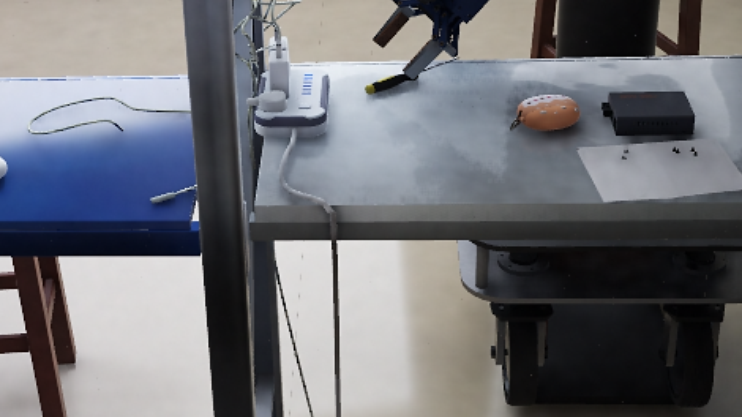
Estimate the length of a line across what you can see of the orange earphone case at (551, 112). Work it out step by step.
Actual size ≈ 7.8 cm
Opposite edges: (518, 112), (580, 112)
Size in pixels = 580 - 518 = 62 px
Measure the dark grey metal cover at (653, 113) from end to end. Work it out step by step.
Actual size ≈ 9.8 cm
Opposite edges: (614, 113), (694, 113)
Size in pixels = 694 - 614 = 80 px
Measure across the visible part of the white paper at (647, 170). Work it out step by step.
Actual size ≈ 17.3 cm
Opposite edges: (589, 175), (735, 165)
Size in pixels = sqrt((735 - 589)^2 + (175 - 165)^2) = 146 px
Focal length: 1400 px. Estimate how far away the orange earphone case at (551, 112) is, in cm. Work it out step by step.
Depth = focal length * actual size / size in pixels = 1400 * 7.8 / 62 = 176.1 cm
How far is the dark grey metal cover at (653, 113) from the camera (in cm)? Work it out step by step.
Depth = focal length * actual size / size in pixels = 1400 * 9.8 / 80 = 171.5 cm
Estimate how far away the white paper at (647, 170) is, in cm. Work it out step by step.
Depth = focal length * actual size / size in pixels = 1400 * 17.3 / 146 = 165.9 cm
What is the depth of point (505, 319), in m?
2.290
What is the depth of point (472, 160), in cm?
171.7
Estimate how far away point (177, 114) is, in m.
1.904
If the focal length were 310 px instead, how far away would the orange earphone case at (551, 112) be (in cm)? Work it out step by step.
Depth = focal length * actual size / size in pixels = 310 * 7.8 / 62 = 39.0 cm
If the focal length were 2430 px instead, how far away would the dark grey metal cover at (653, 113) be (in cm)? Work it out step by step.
Depth = focal length * actual size / size in pixels = 2430 * 9.8 / 80 = 297.7 cm
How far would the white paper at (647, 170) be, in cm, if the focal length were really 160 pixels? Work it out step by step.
Depth = focal length * actual size / size in pixels = 160 * 17.3 / 146 = 19.0 cm
